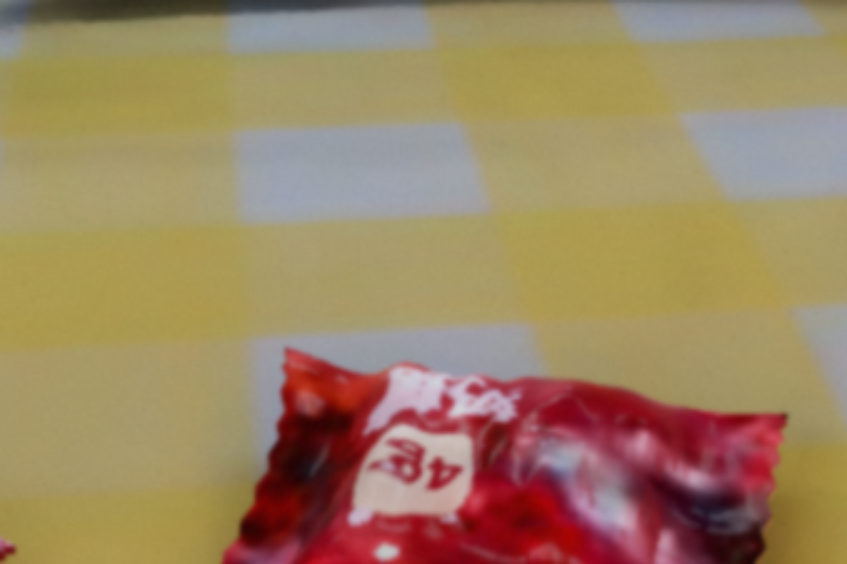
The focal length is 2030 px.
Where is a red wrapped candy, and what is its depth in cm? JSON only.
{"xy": [555, 502], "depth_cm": 15.5}
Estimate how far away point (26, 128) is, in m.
0.246
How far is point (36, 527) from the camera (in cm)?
17.2
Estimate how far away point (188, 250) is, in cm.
21.9
